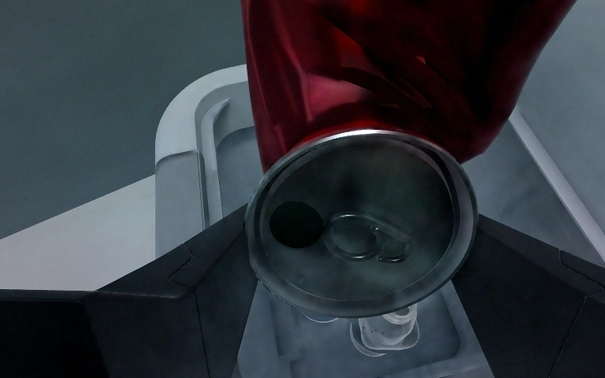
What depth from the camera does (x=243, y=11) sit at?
0.327 ft

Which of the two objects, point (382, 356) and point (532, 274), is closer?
point (532, 274)

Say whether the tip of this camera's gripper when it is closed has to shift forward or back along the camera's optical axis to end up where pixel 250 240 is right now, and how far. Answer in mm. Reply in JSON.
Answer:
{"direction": "back", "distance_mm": 23}

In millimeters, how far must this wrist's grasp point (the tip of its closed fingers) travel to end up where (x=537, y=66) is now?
161

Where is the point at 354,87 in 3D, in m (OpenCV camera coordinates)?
(0.013, -0.026, 0.090)

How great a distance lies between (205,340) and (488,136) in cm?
9.0

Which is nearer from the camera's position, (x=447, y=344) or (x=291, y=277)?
(x=291, y=277)

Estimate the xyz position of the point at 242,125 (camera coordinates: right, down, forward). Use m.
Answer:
(-0.038, -0.040, 0.220)

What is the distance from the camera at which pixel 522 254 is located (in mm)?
69

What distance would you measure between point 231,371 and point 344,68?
0.261 feet

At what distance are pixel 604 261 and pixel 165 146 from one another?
0.22m

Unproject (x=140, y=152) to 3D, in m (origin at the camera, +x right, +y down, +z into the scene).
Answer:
(-0.719, -0.163, 1.547)

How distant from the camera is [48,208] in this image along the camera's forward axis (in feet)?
4.71

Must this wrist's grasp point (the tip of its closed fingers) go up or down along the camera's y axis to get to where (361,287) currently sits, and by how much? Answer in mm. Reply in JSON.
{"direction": "down", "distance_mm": 18}

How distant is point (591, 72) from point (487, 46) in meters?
0.12

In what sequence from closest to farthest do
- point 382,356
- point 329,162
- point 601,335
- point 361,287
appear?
point 601,335 → point 329,162 → point 361,287 → point 382,356

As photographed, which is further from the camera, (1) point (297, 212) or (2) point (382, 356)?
(2) point (382, 356)

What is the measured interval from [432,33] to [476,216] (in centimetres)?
4.5

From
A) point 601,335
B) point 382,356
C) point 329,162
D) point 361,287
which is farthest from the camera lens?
point 382,356

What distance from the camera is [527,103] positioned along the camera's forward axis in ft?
0.67

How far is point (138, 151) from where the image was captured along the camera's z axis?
1.55 meters

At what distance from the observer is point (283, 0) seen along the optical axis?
95 mm

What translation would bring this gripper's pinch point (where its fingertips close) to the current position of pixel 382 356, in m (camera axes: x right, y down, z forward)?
(0.083, 0.194, 0.313)

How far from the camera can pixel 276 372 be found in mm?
323

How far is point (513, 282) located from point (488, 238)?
1.1cm

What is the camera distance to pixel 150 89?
1.74 metres

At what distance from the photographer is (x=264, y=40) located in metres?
0.10
